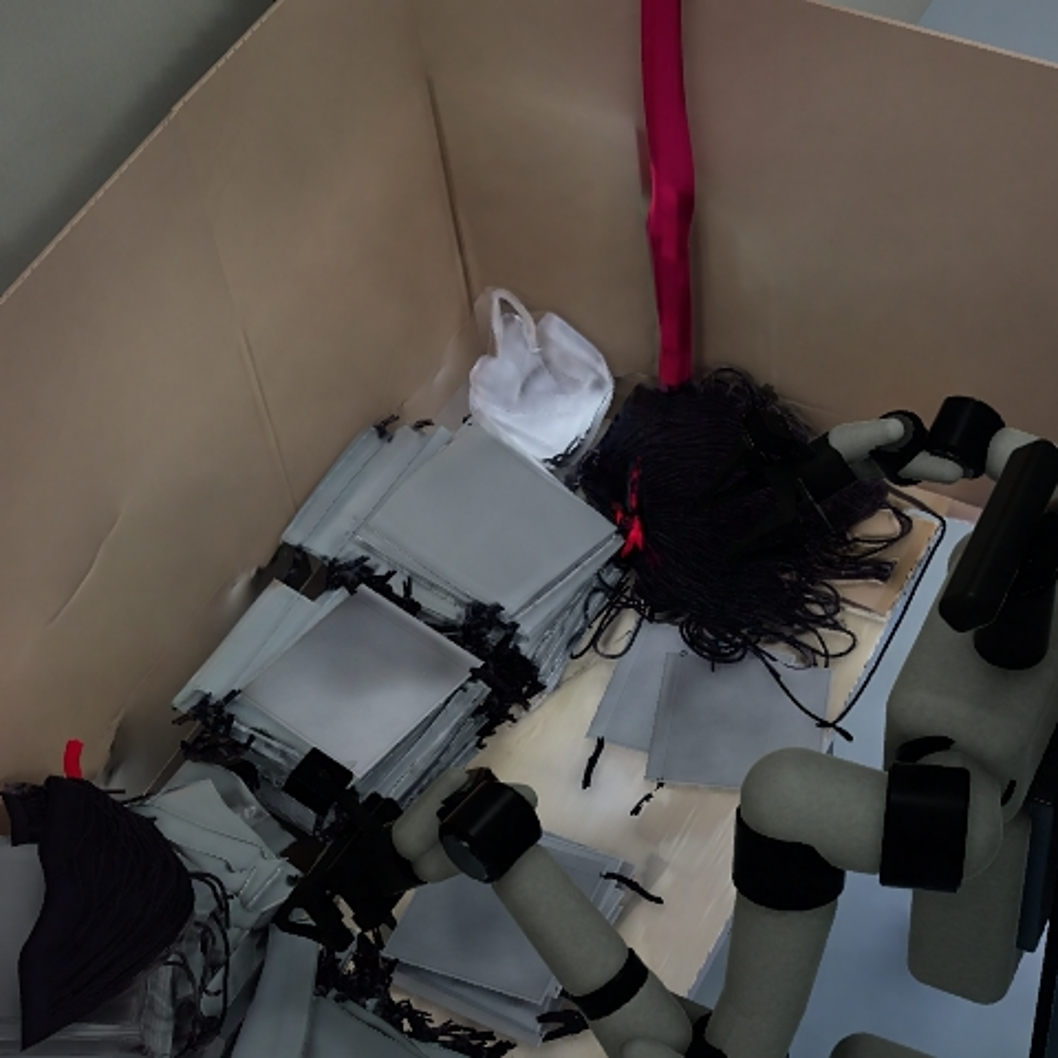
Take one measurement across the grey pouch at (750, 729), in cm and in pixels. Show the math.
Physical size ≈ 16.9 cm
Edges: (655, 718), (824, 739)
Size in the image = √((824 − 655)² + (739 − 718)²) = 170 px
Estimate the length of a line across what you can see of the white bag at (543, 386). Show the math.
Physical size ≈ 14.5 cm
Edges: (489, 346), (598, 427)
Size in the image = √((598 − 489)² + (427 − 346)²) = 136 px
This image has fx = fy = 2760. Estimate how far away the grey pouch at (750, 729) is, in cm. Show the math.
Distance = focal length × physical size / size in the image = 2760 × 16.9 / 170 = 274.4 cm
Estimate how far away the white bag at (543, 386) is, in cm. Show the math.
Distance = focal length × physical size / size in the image = 2760 × 14.5 / 136 = 294.3 cm
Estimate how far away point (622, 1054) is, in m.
2.18
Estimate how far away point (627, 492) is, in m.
2.85
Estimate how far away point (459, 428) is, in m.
2.88
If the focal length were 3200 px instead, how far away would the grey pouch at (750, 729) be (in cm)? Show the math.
Distance = focal length × physical size / size in the image = 3200 × 16.9 / 170 = 318.1 cm
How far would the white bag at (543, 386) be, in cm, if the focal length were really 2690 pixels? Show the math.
Distance = focal length × physical size / size in the image = 2690 × 14.5 / 136 = 286.8 cm
